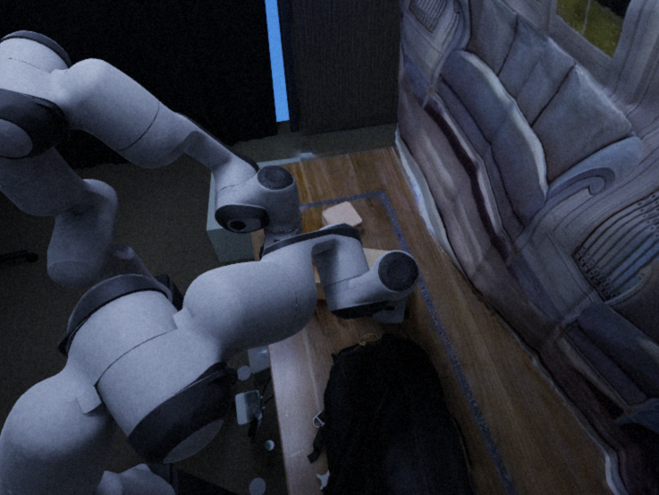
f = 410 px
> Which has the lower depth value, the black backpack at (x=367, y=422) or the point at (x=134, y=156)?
The point at (x=134, y=156)
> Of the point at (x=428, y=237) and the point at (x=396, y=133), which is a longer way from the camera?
The point at (x=396, y=133)
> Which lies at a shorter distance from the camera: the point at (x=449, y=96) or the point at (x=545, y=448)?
The point at (x=545, y=448)
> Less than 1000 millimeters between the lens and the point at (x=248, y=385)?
No
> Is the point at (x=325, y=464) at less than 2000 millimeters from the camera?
Yes
